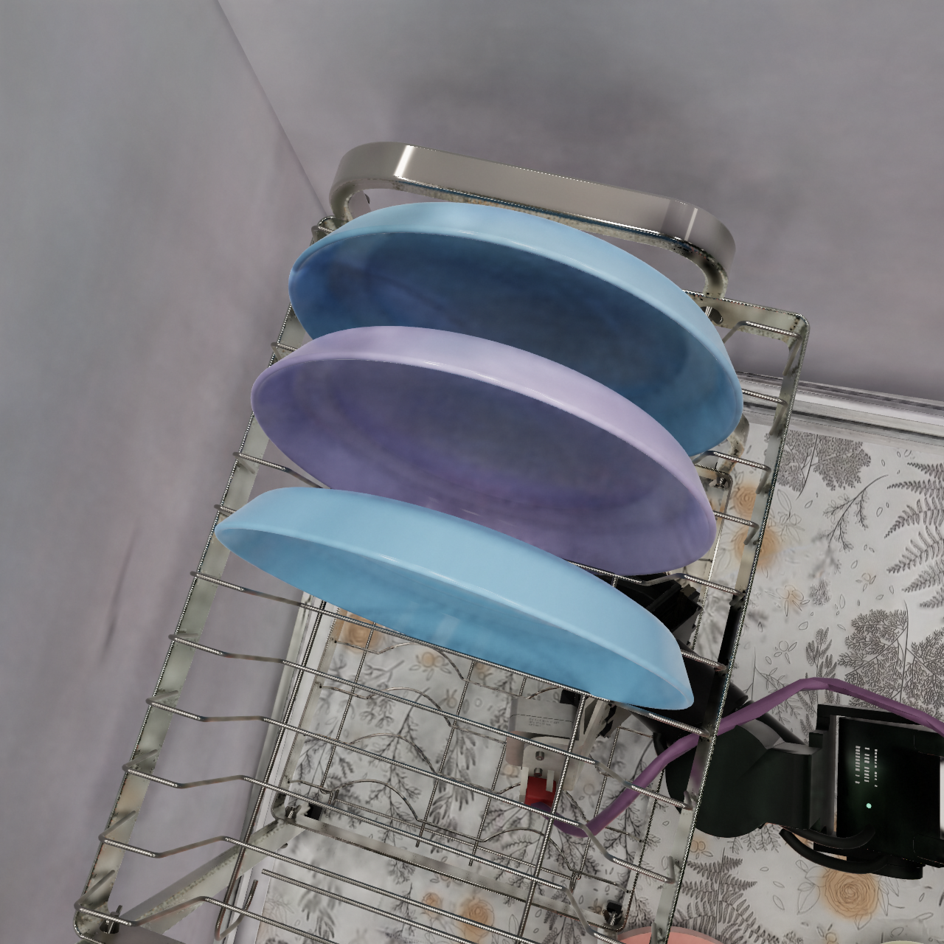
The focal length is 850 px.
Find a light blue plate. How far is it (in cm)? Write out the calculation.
Position in the image: (308, 529)
Opposite edges: (236, 511), (682, 659)
Size in pixels = √((682 − 236)² + (659 − 511)²) = 470 px
Actual size ≈ 16.2 cm
Distance from the camera = focal length × actual size ÷ size in pixels = 850 × 16.2 ÷ 470 = 29.3 cm
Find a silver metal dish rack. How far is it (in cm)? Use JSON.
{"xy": [377, 167], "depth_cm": 39.2}
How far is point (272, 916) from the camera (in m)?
0.72
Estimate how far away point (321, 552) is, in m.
0.41
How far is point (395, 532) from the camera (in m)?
0.27
